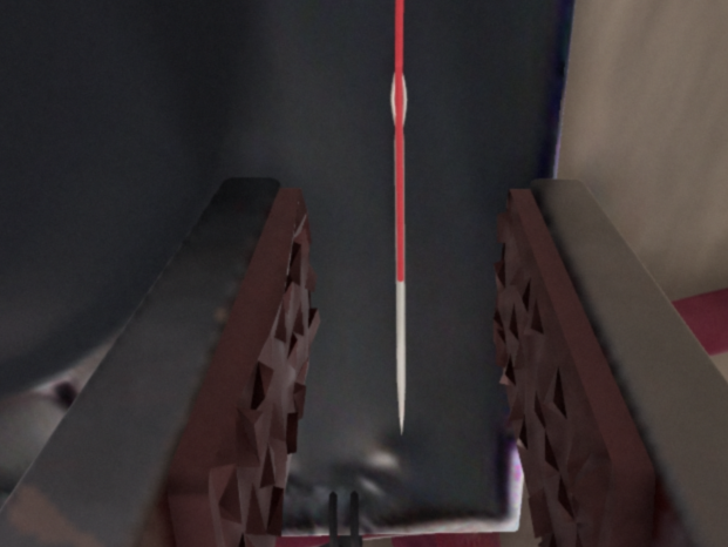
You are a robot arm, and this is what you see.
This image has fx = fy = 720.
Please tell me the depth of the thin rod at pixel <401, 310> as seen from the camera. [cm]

~8.0 cm

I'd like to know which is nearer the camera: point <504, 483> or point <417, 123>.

point <417, 123>

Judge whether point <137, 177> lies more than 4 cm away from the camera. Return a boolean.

true

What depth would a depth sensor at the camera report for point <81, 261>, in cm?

~8.0 cm

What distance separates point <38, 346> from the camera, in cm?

~8.5 cm

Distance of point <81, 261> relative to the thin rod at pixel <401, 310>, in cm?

~3.5 cm

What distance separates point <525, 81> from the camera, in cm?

~6.9 cm

